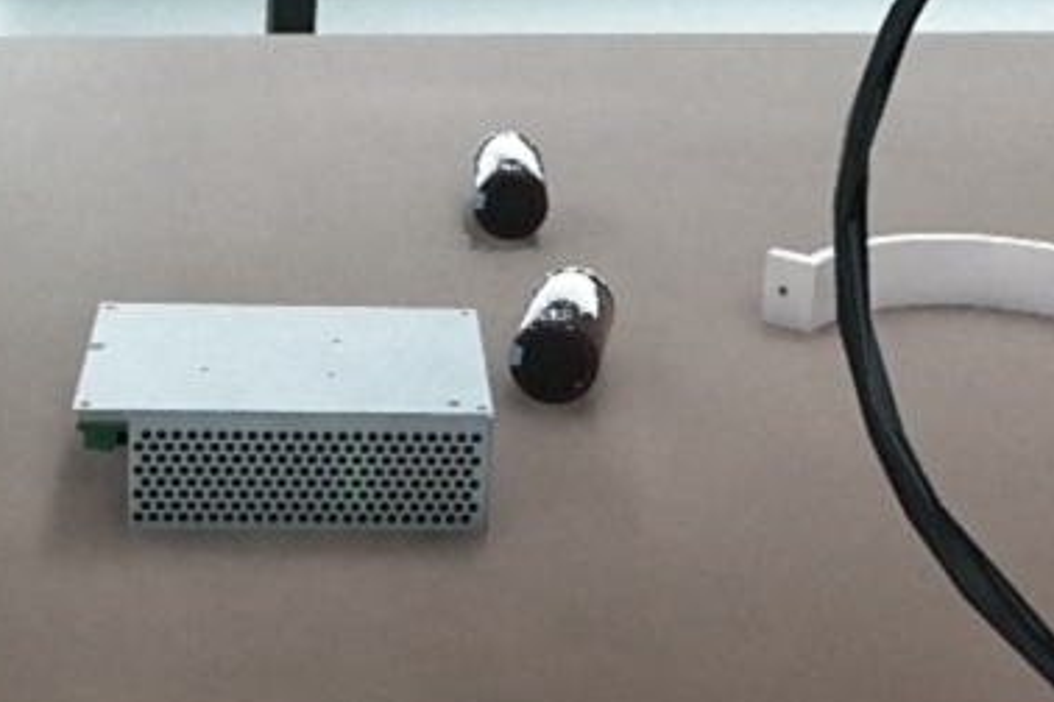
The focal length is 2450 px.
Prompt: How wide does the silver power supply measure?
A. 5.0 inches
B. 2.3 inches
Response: A.

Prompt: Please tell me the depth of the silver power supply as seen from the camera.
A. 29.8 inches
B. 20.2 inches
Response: A.

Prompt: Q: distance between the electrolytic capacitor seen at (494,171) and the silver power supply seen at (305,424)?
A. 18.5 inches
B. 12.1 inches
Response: B.

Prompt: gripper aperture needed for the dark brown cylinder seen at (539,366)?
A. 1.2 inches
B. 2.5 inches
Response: A.

